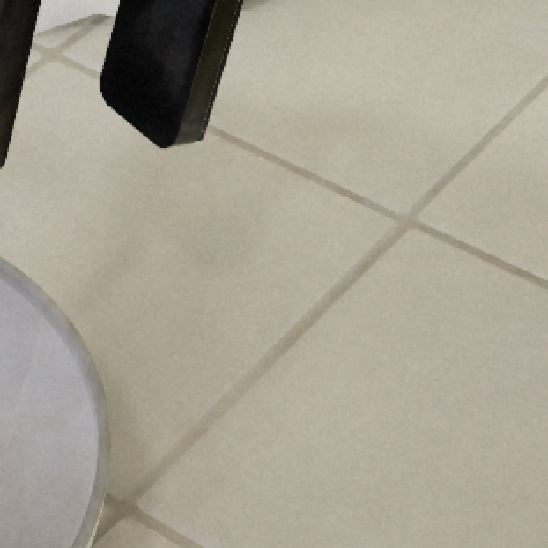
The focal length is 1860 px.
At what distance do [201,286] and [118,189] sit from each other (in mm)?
40

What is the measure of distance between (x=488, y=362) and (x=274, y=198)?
7.2 cm

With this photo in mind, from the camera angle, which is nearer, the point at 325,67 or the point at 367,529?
the point at 367,529

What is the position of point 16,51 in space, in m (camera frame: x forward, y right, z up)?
(0.275, -0.038, 0.033)

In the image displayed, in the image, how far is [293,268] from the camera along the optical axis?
43.6 cm

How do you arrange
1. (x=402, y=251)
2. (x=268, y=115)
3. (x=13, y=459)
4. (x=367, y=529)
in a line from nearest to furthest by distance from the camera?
(x=13, y=459) < (x=367, y=529) < (x=402, y=251) < (x=268, y=115)

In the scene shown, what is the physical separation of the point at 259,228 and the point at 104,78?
0.426ft

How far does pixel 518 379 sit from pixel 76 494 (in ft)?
0.412

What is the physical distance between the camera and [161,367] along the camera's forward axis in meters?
0.411

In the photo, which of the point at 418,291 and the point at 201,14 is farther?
the point at 418,291

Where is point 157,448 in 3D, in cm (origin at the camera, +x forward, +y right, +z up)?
(39.3, -2.5, -3.7)

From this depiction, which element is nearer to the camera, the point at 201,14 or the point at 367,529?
the point at 201,14

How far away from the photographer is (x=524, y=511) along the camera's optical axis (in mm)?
385

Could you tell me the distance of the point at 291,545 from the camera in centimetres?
37.6

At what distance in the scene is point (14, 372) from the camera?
0.348 metres

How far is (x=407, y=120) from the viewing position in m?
0.479

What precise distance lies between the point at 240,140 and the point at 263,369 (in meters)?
0.081

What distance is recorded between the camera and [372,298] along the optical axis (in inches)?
16.92

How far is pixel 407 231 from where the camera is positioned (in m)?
0.448

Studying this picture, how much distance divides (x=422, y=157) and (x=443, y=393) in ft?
0.268

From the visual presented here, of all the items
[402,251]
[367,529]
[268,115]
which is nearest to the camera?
[367,529]

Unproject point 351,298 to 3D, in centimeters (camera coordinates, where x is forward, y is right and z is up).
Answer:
(43.0, 1.8, -0.6)

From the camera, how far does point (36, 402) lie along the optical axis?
1.128 feet
